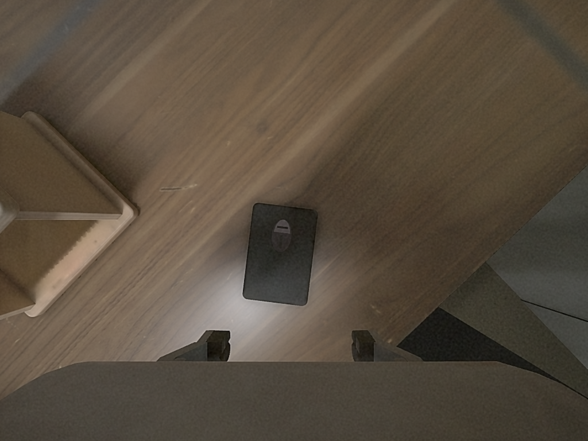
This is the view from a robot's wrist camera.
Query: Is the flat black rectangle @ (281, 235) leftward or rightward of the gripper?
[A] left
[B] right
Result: A
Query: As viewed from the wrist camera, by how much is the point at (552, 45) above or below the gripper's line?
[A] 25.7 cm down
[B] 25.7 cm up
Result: B
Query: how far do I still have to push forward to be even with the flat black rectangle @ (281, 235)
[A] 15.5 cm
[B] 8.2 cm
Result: B
